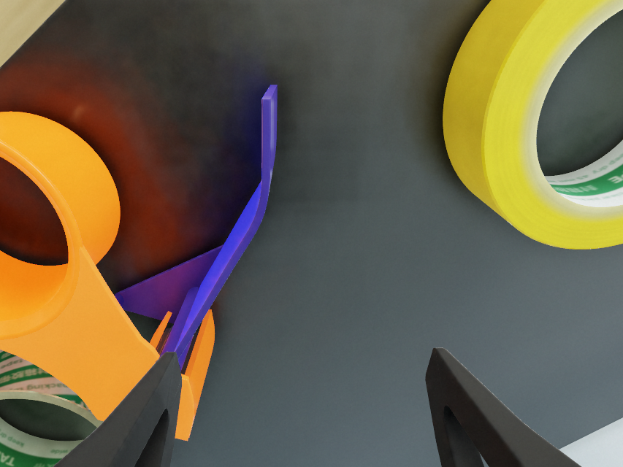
Query: Distance of point (361, 446) relative to point (559, 295) (cm)? Number only.
Result: 15.9
Query: Depth estimate for point (97, 423), please. (Unit: cm) Number only.
Result: 20.3
Query: What's the z-distance of point (206, 195) from the camera (cm)? Number only.
Result: 19.6
Query: Looking at this photo, what's the depth of point (122, 43) (cm)? Number only.
Result: 16.3
Query: How much more remote from the camera is point (559, 295) than point (198, 65) (cm)? Number only.
Result: 8.2
Query: Is point (216, 2) further back in the scene than point (361, 446)? True or false?
Result: false
